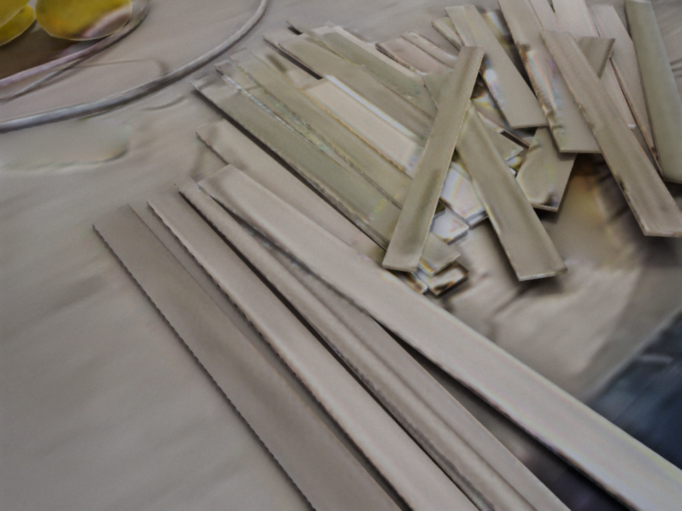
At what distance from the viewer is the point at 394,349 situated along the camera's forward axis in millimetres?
155

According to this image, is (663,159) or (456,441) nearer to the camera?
(456,441)

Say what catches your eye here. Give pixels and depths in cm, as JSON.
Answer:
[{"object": "grey cord", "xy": [259, 14], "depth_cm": 32.0}]

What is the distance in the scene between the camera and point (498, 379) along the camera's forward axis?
0.14m

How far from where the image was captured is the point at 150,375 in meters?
0.16

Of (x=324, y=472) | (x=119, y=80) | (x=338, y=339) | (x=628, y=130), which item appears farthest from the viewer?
(x=119, y=80)

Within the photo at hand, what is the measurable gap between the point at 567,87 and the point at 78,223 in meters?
0.20

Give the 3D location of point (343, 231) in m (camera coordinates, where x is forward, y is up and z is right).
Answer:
(0.190, 0.008, 0.001)

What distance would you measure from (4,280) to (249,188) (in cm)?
8.6

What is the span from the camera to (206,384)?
0.15 metres

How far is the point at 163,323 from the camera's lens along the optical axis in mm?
170

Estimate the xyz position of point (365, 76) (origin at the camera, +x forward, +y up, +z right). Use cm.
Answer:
(25.9, 8.1, 1.1)

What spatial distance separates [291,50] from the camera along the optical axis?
282 millimetres

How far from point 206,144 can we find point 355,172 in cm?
6.8

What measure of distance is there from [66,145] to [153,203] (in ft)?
0.22

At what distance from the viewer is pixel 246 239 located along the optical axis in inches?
7.38

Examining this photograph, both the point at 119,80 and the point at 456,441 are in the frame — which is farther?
the point at 119,80

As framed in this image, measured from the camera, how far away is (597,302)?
0.542ft
